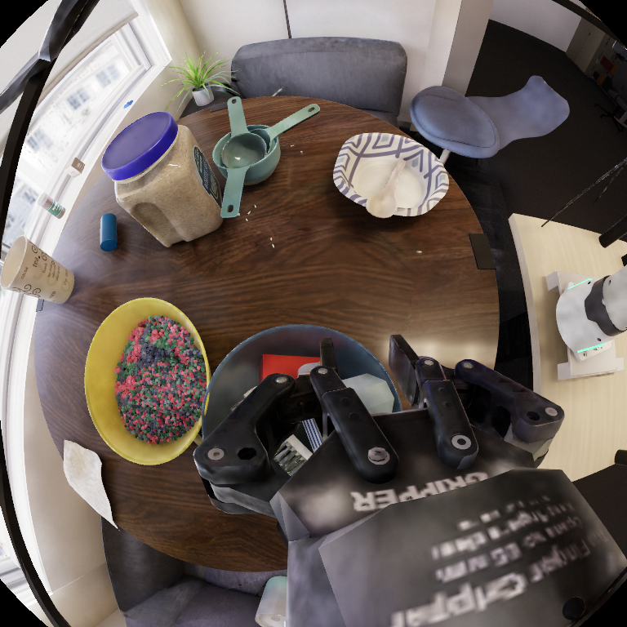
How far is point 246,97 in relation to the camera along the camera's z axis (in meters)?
1.245

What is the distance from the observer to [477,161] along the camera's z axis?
1.482 meters

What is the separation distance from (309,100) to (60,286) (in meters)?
0.539

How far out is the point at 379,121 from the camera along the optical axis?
38.8 cm

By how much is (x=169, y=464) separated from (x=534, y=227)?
3.051 ft

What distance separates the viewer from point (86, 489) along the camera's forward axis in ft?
0.876

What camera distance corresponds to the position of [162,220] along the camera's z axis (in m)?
0.301

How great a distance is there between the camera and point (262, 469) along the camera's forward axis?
75 millimetres

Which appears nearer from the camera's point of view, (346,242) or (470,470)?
(470,470)

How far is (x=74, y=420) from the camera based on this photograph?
0.985 ft

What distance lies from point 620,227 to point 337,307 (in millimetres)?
918

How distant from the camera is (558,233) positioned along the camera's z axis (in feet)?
1.868

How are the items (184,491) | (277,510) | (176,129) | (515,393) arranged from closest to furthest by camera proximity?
(277,510) < (515,393) < (176,129) < (184,491)

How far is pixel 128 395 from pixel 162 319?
0.104 meters

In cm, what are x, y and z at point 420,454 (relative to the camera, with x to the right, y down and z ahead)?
(3.2, 4.3, 7.4)

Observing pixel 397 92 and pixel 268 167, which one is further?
pixel 397 92

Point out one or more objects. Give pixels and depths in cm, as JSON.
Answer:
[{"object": "gravel", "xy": [153, 354], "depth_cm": 28.4}, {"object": "beige paper cup", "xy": [31, 270], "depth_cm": 26.2}, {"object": "clear container", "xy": [159, 201], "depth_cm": 25.9}, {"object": "chair", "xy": [429, 108], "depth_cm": 124.0}, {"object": "yellow bowl", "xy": [105, 345], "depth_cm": 27.2}, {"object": "blue lid", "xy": [157, 126], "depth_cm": 21.8}]

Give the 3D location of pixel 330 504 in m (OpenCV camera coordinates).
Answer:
(0.004, 0.048, 0.060)
